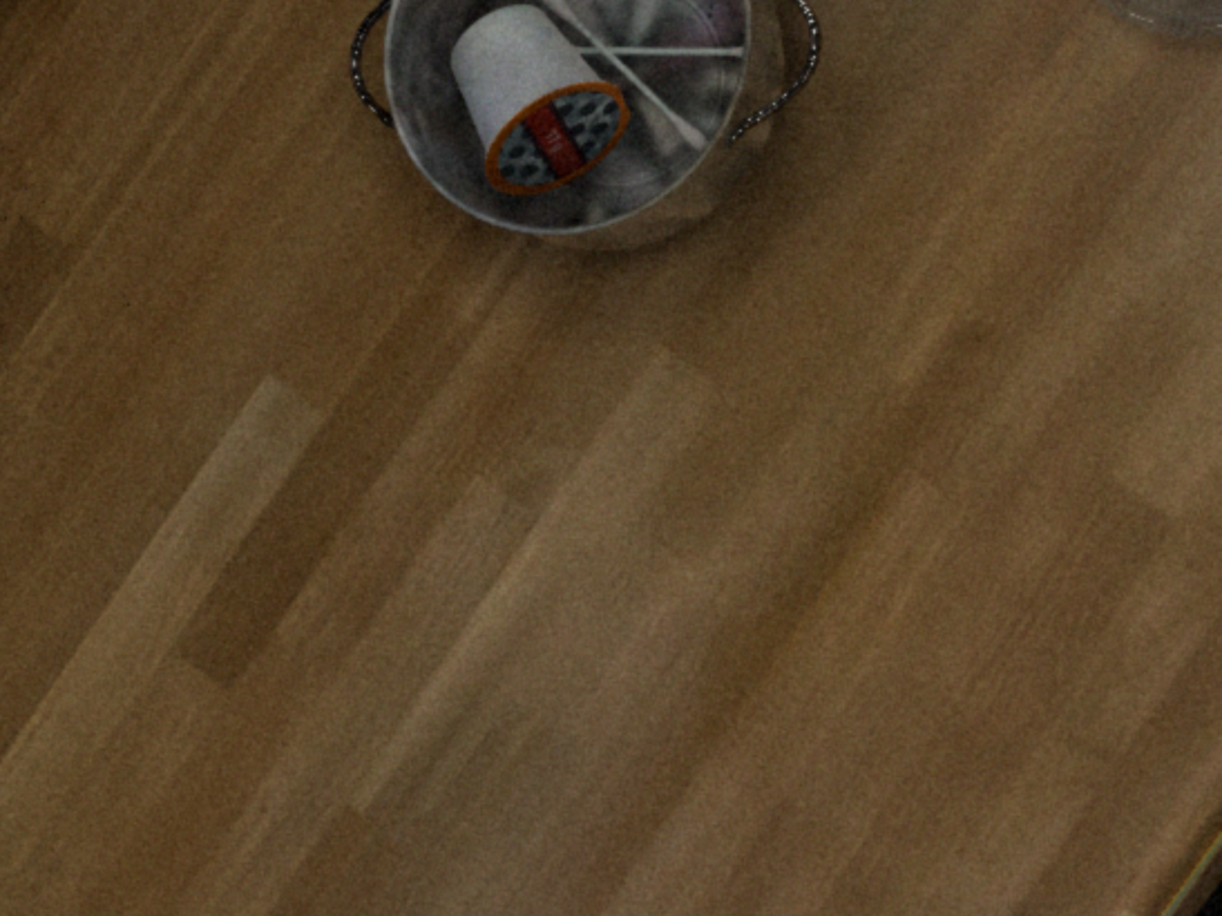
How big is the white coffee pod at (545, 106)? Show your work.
True size: about 5.9 cm
Edges: (511, 4), (570, 180)
Size in pixels = sqrt((570 - 511)^2 + (180 - 4)^2) = 186 px
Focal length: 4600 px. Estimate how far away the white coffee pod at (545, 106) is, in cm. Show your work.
Depth = focal length * true size / size in pixels = 4600 * 5.9 / 186 = 145.9 cm
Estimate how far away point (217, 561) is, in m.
1.498
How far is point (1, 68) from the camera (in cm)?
155.5
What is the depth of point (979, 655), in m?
1.402
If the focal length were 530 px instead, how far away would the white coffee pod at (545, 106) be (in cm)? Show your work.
Depth = focal length * true size / size in pixels = 530 * 5.9 / 186 = 16.8 cm
